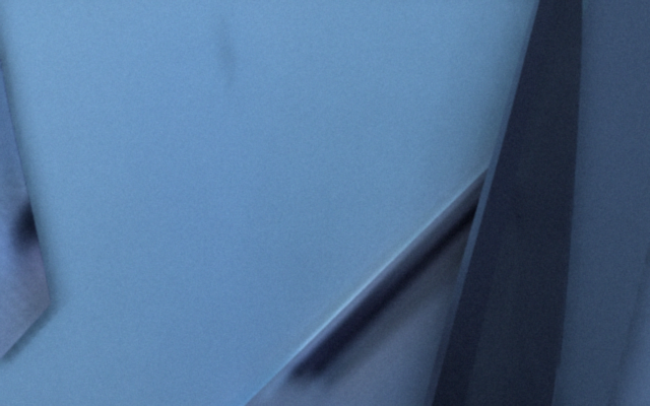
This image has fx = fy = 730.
(1) From where this photo was taken, how far away is point [530, 90]? A rough figure will do.
Solution: About 14 cm.
(2) Find out if point [571, 295] is farther than 29 cm from the camera
(yes/no)
Solution: no
(3) Estimate how far from the lens point [582, 161] is. A rough figure will do.
Solution: Depth: 15 cm.
(4) how far is it point [494, 157] to point [582, 161]
A rough figure will do.
Solution: Best guess: 2 cm.
(5) camera to point [494, 157] distance pls
A rough figure will do.
Solution: Estimated at 14 cm.
(6) Would you say point [589, 320] sits under 7 cm away from the camera? (yes/no)
Solution: no
(7) what's the real distance point [612, 68] to point [589, 320]
A rough figure will do.
Solution: Best guess: 5 cm.
(8) camera to point [612, 68] distance pls
A rough figure will do.
Solution: Around 15 cm.
